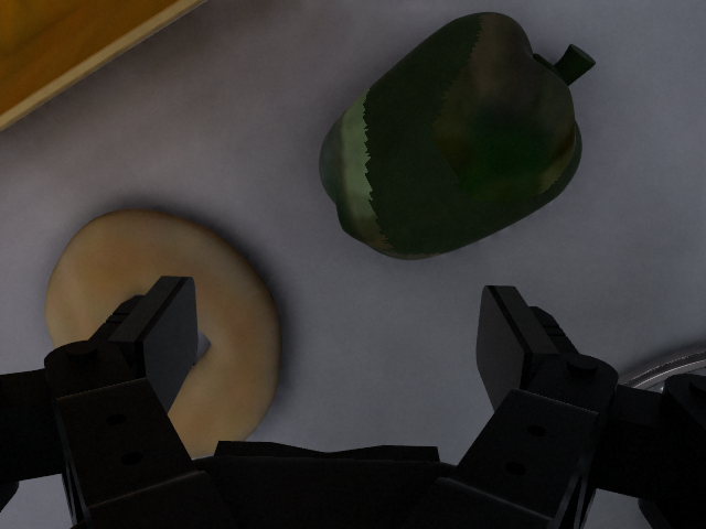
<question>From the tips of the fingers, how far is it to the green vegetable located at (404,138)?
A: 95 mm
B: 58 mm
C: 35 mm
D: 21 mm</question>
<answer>B</answer>
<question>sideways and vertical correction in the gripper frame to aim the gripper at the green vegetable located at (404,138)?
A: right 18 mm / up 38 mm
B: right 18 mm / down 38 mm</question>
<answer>A</answer>
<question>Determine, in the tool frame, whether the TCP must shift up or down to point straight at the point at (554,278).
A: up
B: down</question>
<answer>B</answer>
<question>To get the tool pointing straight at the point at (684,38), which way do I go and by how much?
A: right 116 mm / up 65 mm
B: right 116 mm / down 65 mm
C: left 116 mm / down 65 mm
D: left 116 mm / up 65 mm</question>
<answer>A</answer>
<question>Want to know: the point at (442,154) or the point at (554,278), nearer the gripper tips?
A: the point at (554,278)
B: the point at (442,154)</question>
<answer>B</answer>
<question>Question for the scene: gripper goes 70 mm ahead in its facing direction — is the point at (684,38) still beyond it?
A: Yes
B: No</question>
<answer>A</answer>
